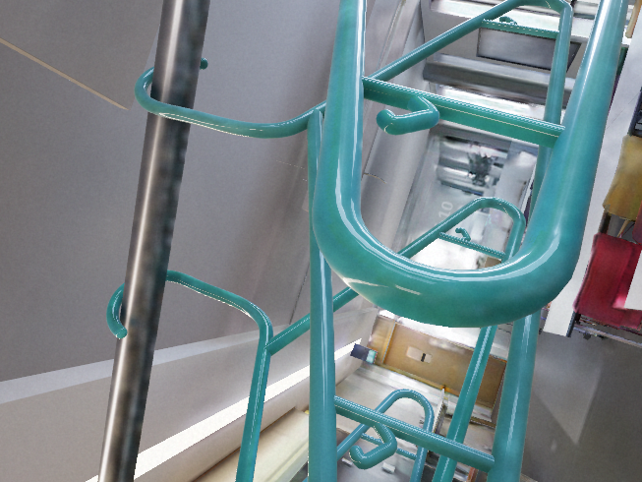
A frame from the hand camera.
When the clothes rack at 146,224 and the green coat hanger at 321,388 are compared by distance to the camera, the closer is the green coat hanger.
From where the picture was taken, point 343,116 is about 0.110 meters away.
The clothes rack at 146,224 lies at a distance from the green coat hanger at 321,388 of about 0.190 meters.
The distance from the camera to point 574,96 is 0.123 meters.
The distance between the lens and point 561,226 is 0.087 meters.
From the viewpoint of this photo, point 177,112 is 0.267 meters away.
